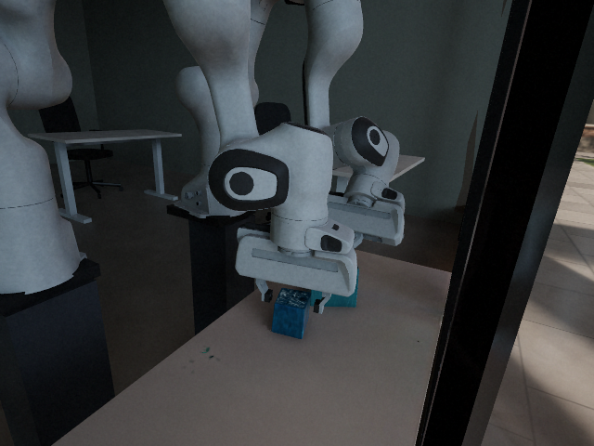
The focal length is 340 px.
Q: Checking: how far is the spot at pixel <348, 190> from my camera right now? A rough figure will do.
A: 71 cm from the camera.
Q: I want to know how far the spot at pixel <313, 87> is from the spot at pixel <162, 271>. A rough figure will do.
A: It's about 190 cm.
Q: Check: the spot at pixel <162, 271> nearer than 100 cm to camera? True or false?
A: False.
